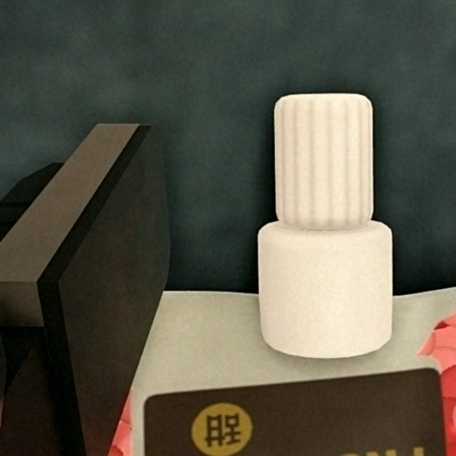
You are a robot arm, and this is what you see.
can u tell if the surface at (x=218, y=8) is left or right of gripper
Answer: Left, as far as I can tell.
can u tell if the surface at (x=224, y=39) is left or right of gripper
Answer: Left, as far as I can tell.
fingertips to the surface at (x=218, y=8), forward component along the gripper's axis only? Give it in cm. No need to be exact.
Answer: Still 3cm.
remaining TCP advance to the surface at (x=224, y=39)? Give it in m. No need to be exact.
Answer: 0.03m from the fingertips.
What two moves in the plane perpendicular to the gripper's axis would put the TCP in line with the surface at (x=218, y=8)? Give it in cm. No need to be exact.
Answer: Move 2cm to the left and 2cm up.
